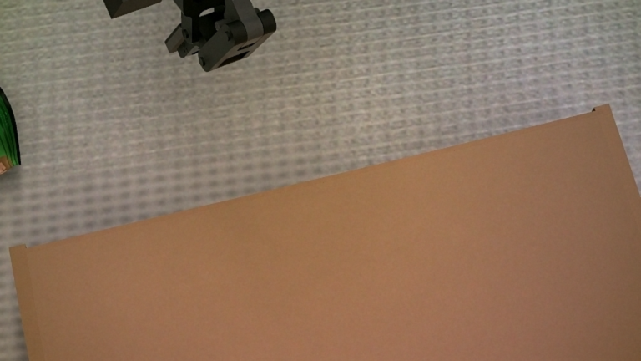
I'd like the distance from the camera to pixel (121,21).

39.6 inches

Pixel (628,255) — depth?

33.5 inches

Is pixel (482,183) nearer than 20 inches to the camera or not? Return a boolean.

false

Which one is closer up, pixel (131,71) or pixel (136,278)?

pixel (136,278)

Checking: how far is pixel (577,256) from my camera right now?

33.4 inches

